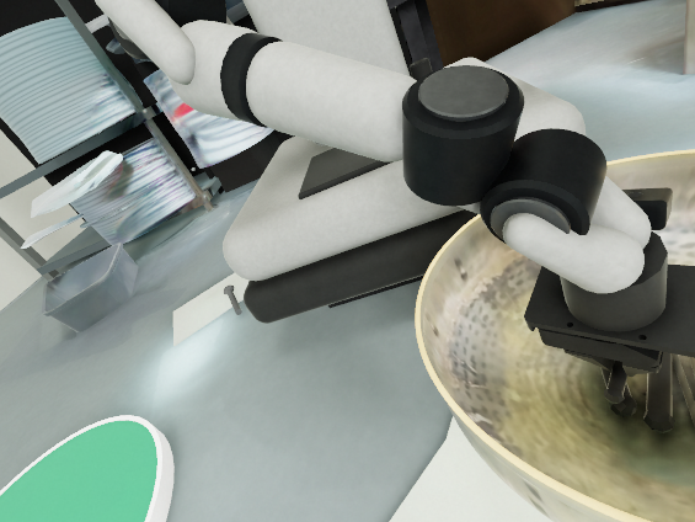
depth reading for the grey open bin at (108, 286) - 101 cm
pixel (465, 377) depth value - 35 cm
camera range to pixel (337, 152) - 56 cm
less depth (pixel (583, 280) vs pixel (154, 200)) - pixel (583, 280)
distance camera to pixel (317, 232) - 47 cm
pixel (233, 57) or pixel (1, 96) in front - pixel (233, 57)
